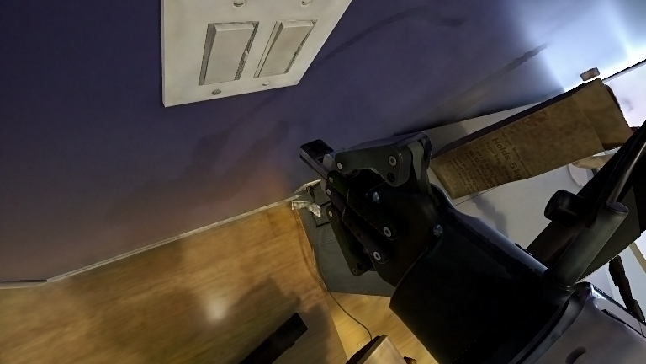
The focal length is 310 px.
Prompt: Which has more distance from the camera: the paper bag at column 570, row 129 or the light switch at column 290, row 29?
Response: The paper bag is further.

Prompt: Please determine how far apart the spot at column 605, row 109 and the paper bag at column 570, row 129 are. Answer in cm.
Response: Looks like 6.3 cm.

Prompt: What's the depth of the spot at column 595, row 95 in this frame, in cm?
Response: 56.8 cm from the camera.

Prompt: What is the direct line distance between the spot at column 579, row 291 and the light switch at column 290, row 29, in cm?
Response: About 22.2 cm.

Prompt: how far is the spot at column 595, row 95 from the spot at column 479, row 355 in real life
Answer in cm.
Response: My estimate is 64.8 cm.

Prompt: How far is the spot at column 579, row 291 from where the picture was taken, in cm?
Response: About 14.5 cm.

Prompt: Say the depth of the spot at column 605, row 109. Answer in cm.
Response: It's roughly 56.9 cm from the lens.

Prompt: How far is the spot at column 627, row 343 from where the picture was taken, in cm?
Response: About 8.1 cm.

